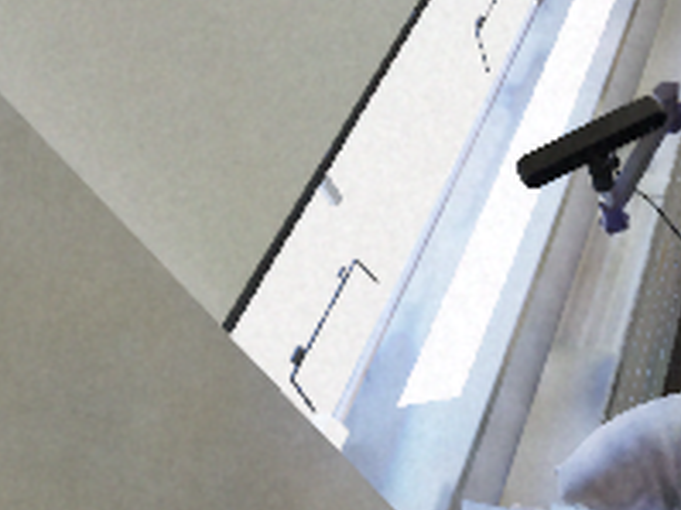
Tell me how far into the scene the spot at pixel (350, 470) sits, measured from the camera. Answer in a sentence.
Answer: From the lens, the spot at pixel (350, 470) is about 39.5 inches away.
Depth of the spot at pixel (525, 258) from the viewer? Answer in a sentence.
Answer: From the look of it, the spot at pixel (525, 258) is 57.3 inches from the camera.
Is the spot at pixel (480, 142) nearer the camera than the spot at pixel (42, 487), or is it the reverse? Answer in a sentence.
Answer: When the spot at pixel (480, 142) and the spot at pixel (42, 487) are compared by distance to the camera, the closer is the spot at pixel (42, 487).
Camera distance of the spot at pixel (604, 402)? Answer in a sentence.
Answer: Relative to the camera, the spot at pixel (604, 402) sits at a depth of 54.1 inches.
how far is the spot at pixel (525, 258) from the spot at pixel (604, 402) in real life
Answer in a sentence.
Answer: The distance from the spot at pixel (604, 402) to the spot at pixel (525, 258) is 11.3 inches.
